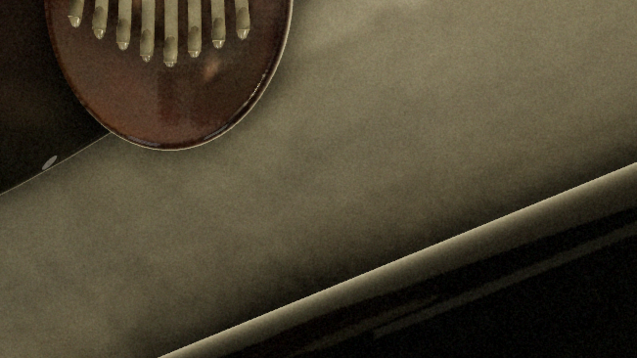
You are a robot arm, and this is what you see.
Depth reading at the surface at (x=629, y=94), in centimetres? 23.9 cm.
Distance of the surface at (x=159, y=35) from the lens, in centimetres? 21.6 cm.
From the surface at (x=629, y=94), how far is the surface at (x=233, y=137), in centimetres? 10.2 cm.
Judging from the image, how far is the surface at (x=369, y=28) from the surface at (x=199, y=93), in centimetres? 4.8 cm.
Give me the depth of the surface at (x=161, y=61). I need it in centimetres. 21.7 cm.
